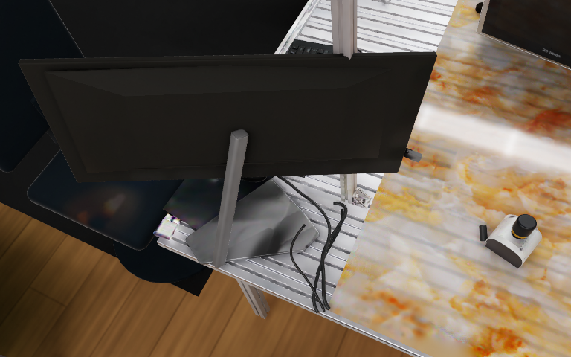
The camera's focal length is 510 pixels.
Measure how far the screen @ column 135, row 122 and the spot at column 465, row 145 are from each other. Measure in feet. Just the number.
2.5
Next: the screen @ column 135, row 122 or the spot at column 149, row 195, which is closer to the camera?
screen @ column 135, row 122
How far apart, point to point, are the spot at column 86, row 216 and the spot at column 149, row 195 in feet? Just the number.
0.6
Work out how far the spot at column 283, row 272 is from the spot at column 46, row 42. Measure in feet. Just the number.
3.3
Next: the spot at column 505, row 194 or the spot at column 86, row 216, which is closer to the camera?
spot at column 505, row 194
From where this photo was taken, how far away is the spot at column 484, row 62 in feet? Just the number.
4.3
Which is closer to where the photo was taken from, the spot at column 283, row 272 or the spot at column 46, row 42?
spot at column 283, row 272
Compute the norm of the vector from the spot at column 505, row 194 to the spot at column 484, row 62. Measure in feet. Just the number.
1.3
